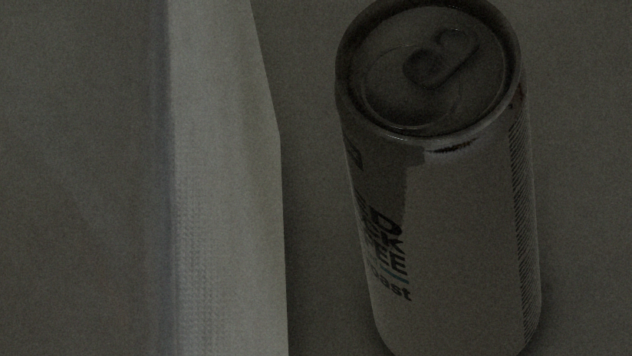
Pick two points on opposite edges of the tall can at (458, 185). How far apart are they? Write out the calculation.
True size ~ 5.6 cm
Opposite edges: (352, 193), (533, 181)
Size in the image = sqrt((533 - 352)**2 + (193 - 181)**2) = 181 px
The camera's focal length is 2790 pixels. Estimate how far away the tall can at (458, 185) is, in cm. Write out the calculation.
Depth = focal length * true size / size in the image = 2790 * 5.6 / 181 = 86.3 cm
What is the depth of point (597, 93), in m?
0.978
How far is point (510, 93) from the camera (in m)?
0.801
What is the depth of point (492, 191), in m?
0.828
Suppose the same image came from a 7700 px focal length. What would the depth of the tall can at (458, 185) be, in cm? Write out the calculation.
Depth = focal length * true size / size in the image = 7700 * 5.6 / 181 = 238.2 cm
